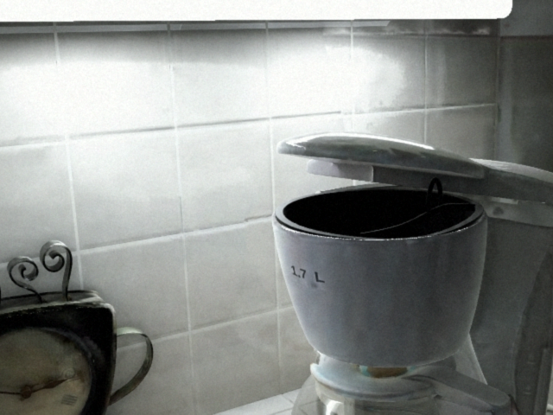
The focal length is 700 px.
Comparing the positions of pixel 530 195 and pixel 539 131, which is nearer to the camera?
pixel 530 195

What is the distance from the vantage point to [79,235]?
708 millimetres

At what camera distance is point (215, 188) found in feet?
2.524

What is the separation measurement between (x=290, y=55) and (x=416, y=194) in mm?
322

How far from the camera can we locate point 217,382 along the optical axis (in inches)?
32.04

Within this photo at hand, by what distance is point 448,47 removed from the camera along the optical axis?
34.92 inches

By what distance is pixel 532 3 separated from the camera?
945 millimetres

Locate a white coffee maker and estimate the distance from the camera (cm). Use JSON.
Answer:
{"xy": [489, 304], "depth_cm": 47.2}

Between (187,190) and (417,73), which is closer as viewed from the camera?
(187,190)

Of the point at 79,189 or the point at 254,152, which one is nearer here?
the point at 79,189

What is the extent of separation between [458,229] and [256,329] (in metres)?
0.453

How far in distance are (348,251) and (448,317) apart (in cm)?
8.1

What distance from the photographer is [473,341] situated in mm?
485

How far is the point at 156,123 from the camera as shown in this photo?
0.725 m

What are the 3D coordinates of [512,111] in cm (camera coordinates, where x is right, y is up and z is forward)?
(32.8, 13.4, 96.4)

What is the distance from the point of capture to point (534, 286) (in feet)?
1.507

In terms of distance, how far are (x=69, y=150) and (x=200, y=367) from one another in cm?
28.9

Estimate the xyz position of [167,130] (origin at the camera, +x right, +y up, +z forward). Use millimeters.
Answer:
(-114, 81, 732)
